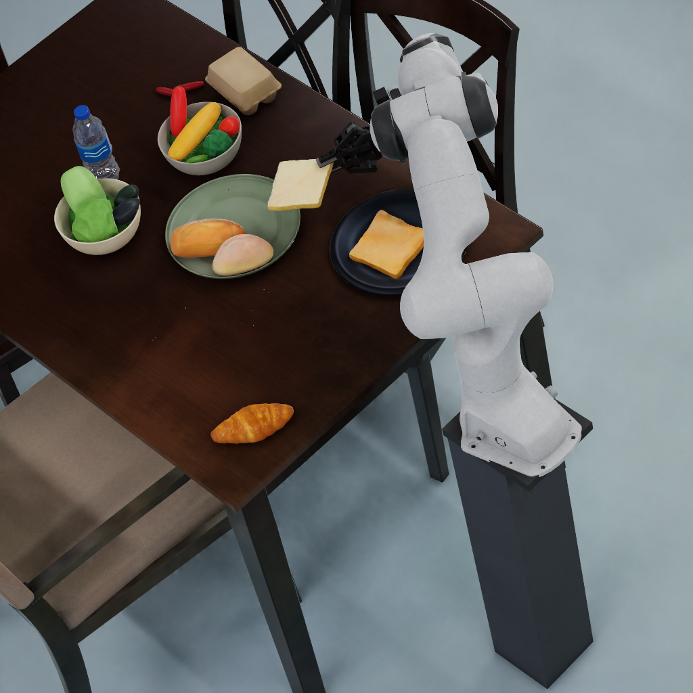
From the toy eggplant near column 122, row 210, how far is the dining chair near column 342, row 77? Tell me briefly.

Approximately 0.62 metres.

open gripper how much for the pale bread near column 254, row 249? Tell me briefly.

Looks like 0.07 metres.

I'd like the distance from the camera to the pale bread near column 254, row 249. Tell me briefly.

Depth: 4.65 metres.

